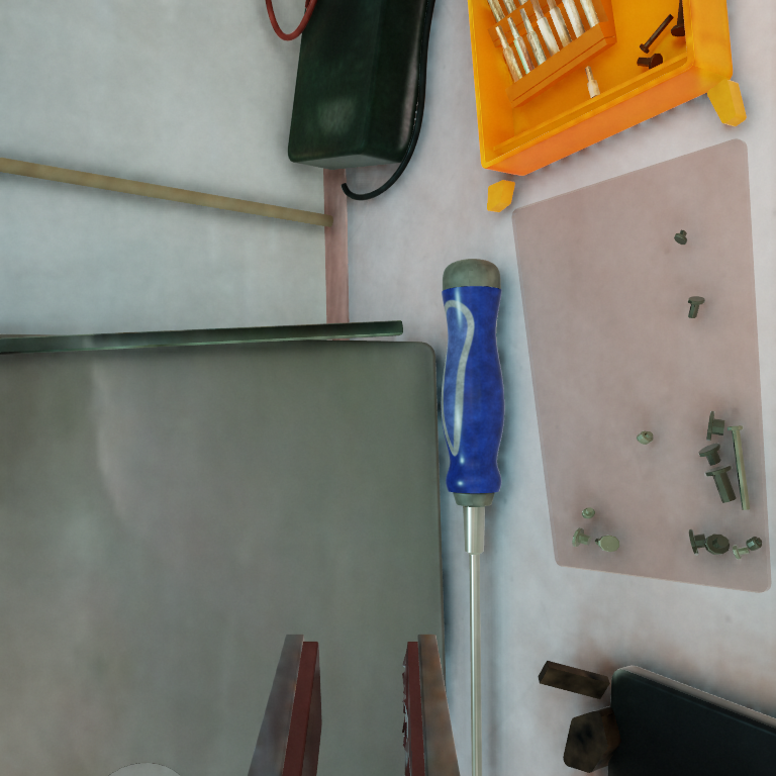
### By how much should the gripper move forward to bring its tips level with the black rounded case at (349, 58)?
Approx. 256 mm.

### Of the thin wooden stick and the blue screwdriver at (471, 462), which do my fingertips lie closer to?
The blue screwdriver.

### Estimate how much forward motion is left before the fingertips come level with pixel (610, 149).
Approx. 148 mm.

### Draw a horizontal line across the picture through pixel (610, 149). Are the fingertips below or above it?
Below.

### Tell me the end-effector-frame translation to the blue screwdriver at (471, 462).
Right: 36 mm, down: 17 mm, forward: 134 mm.

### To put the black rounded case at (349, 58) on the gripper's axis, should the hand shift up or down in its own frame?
Up.

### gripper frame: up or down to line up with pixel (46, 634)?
Down.

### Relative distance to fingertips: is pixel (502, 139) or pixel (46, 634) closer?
Pixel (46, 634).

